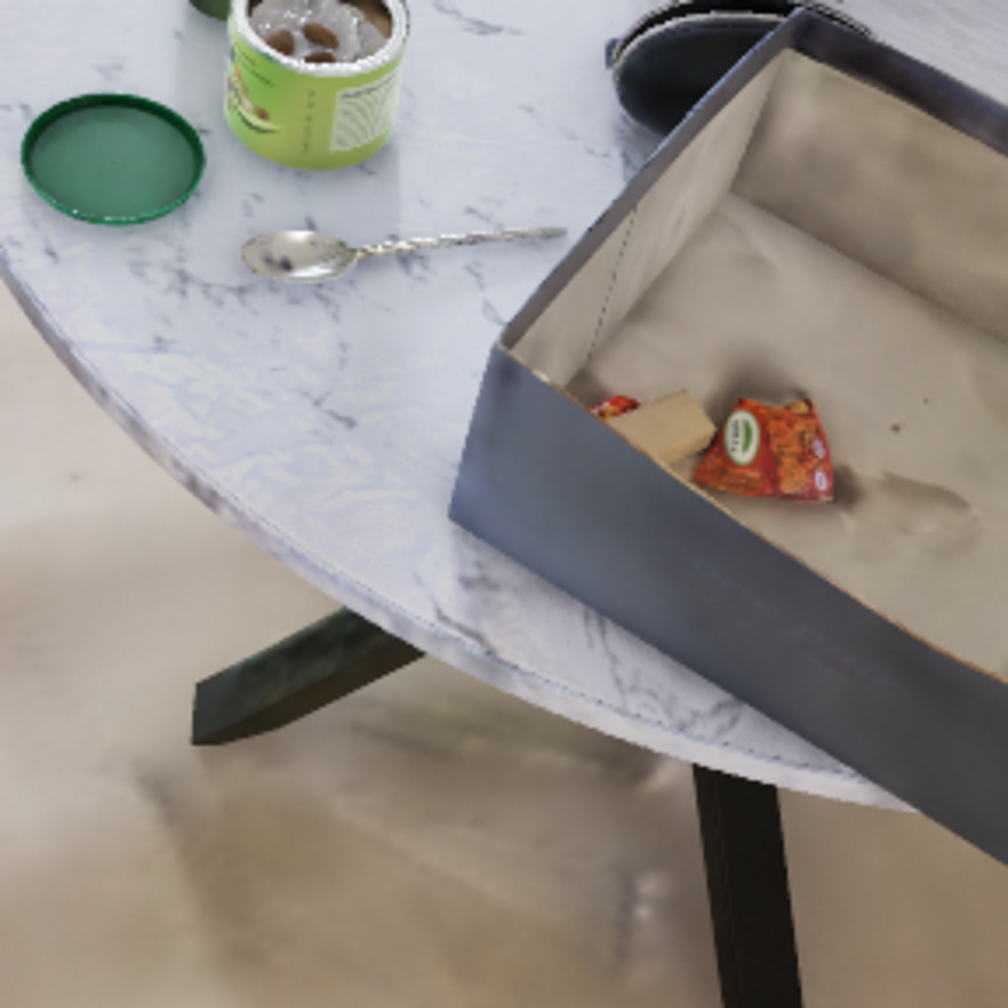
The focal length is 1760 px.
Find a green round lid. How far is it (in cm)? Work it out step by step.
Position in the image: (110, 166)
Edges: (21, 159), (206, 159)
Size in the image = 206 - 21 = 185 px
Real size: about 8.8 cm
Distance from the camera = focal length * real size / size in the image = 1760 * 8.8 / 185 = 83.7 cm
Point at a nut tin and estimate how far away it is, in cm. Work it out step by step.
Position in the image: (320, 99)
Edges: (224, 85), (398, 85)
Size in the image = 398 - 224 = 174 px
Real size: about 8.5 cm
Distance from the camera = focal length * real size / size in the image = 1760 * 8.5 / 174 = 86.0 cm
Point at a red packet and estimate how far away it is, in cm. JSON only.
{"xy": [799, 421], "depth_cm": 80.8}
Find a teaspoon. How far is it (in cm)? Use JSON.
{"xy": [274, 257], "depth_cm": 82.4}
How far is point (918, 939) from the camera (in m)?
1.480
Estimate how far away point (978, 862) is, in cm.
153.3
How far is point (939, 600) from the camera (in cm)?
77.0
